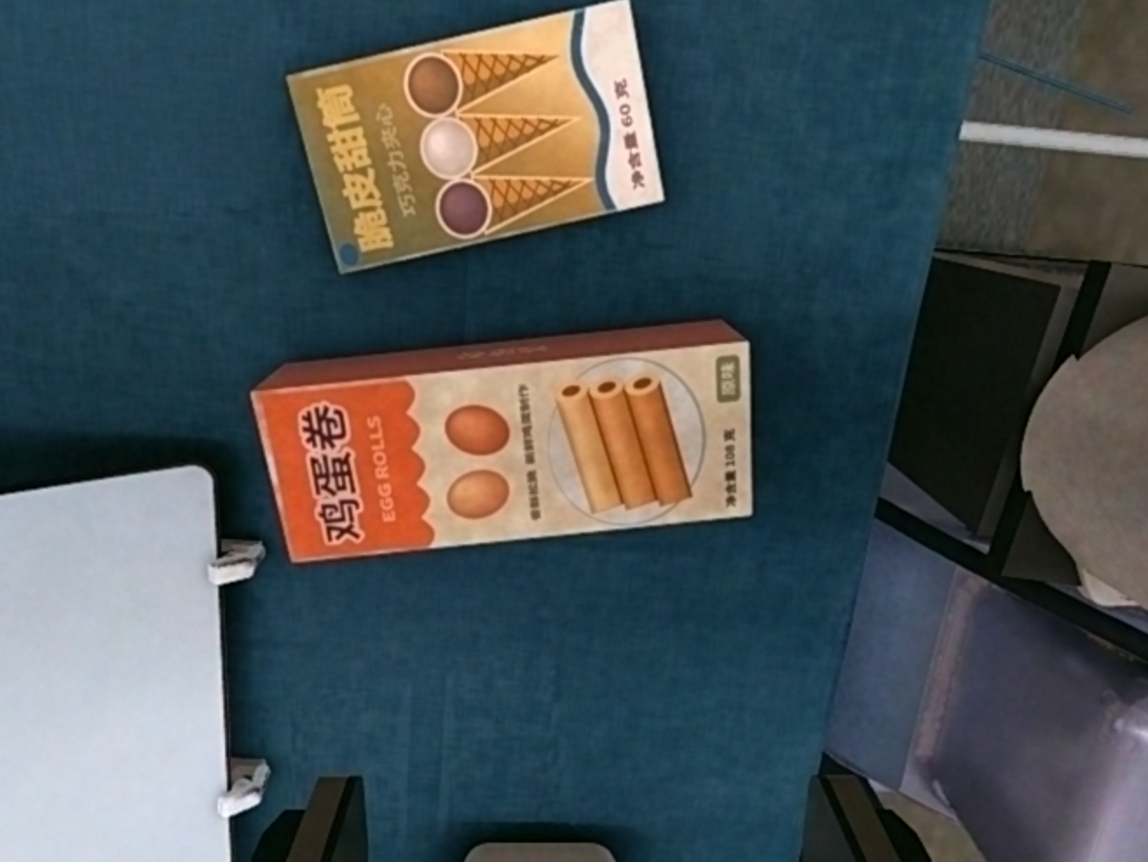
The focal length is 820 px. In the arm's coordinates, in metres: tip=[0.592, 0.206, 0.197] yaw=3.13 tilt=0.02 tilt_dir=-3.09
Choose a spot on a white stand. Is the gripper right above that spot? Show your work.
White stand: at (239, 791)
Spot straight below the gripper: (551, 417)
Gap right in the image ≈ -0.171 m
Gap up in the image ≈ -0.223 m
Image right, in the arm's axes = (cos(yaw), sin(yaw)) = (cos(3.13), sin(3.13)) = (-1.000, 0.012)
Image up, in the arm's axes = (-sin(yaw), cos(yaw)) = (-0.012, -1.000)
Move = gap right * image right + gap up * image up = -0.171 * (-1.000, 0.012) + (-0.223) * (-0.012, -1.000) = (0.174, 0.221) m
Target = tip + move = (0.592, 0.206) + (0.174, 0.221) = (0.766, 0.427) m
Length of the move = sqrt(0.174^2 + 0.221^2) = 0.281 m
Lined up (within 0.02 m)? 0.281 >= 0.02, so no
